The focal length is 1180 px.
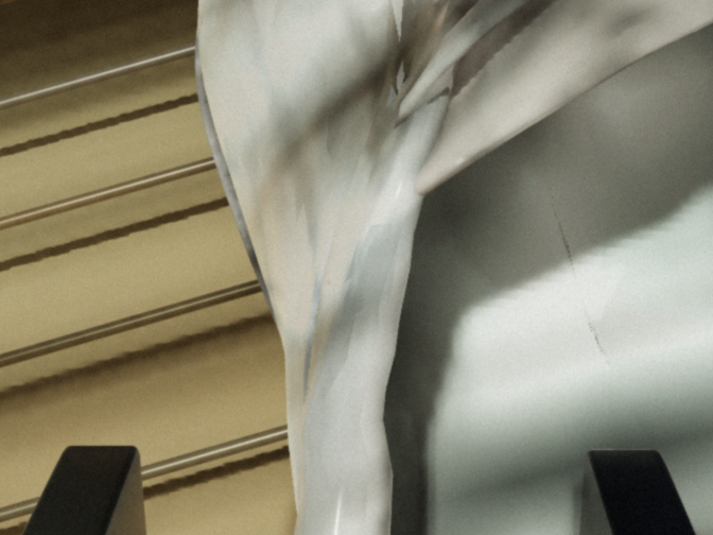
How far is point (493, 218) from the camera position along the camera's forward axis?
0.651 ft

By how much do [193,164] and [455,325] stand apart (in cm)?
8.0

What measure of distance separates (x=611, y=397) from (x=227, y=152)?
0.240 ft

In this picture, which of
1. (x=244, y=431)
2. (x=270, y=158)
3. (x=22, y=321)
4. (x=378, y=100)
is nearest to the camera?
(x=378, y=100)

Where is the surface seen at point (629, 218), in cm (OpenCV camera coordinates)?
(4.5, -0.8, 19.4)

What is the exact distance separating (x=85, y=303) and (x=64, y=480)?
163mm

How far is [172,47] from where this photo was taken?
0.986 ft

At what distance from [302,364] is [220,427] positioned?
0.360 feet

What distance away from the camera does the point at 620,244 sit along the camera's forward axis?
7.56 inches

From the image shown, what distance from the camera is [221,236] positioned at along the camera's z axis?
27.1 cm

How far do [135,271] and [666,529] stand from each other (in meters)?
0.187

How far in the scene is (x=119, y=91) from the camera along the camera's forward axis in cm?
29.6

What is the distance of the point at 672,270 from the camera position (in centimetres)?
18.8

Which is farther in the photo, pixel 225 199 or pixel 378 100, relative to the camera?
pixel 225 199

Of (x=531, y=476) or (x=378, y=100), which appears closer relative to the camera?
(x=378, y=100)

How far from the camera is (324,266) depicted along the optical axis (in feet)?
0.446

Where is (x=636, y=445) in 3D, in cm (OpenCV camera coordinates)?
(4.1, 2.6, 17.3)

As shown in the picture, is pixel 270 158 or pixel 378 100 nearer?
pixel 378 100

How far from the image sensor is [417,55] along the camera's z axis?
13.2cm

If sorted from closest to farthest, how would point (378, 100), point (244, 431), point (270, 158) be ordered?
1. point (378, 100)
2. point (270, 158)
3. point (244, 431)

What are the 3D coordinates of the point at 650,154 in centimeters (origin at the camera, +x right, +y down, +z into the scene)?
(5.0, -1.9, 20.0)

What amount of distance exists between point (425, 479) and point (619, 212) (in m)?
0.055

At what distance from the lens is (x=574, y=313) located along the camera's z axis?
0.613ft
